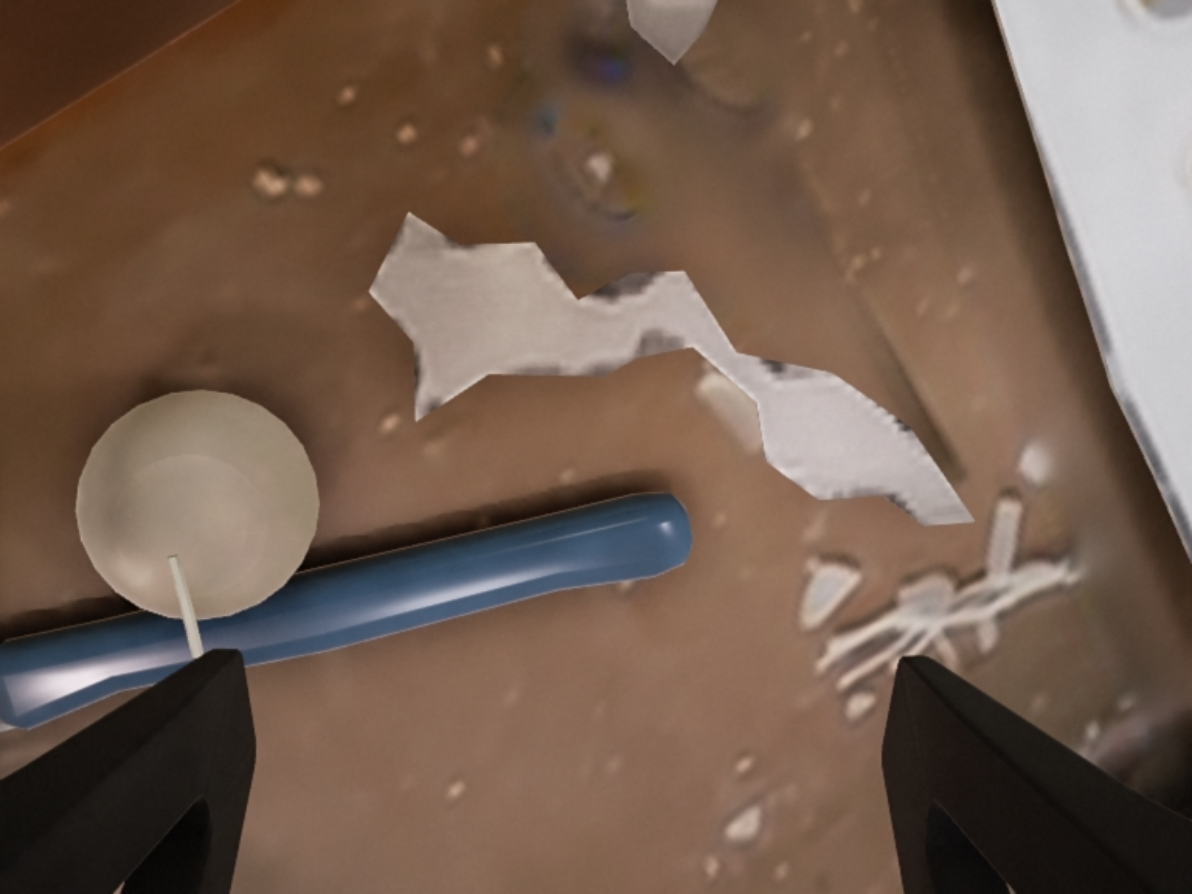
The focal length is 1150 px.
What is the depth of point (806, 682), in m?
0.221
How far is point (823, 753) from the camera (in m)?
0.225
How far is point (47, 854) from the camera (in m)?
0.074
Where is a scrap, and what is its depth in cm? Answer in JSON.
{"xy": [457, 342], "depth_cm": 19.2}
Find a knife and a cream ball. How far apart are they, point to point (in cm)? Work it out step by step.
Knife: pixel (634, 548), depth ≈ 19.7 cm
Cream ball: pixel (232, 478), depth ≈ 16.0 cm
Gap across the image ≈ 5.9 cm
Depth gap = 19.7 − 16.0 = 3.7 cm
Straight-line distance = √(gap across the image² + depth gap²) = √(5.9² + 3.7²) = 7.0 cm
